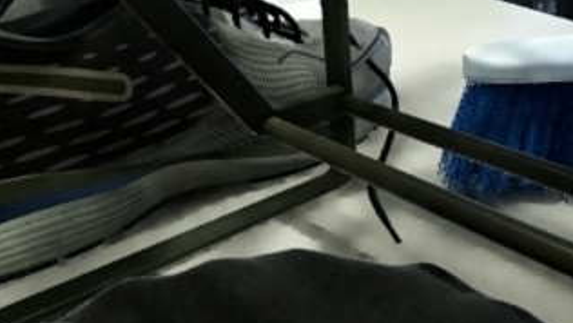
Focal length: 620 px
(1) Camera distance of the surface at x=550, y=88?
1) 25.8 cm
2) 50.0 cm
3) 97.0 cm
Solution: 1
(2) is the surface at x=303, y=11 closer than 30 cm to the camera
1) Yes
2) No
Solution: 2
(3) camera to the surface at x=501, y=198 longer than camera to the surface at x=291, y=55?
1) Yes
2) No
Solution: 2
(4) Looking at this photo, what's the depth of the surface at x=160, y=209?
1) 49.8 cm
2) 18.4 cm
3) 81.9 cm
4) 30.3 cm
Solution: 4
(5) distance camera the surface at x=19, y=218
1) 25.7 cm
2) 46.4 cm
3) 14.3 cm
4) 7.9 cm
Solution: 1
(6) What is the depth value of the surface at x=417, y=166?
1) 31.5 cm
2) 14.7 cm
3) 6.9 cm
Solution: 1
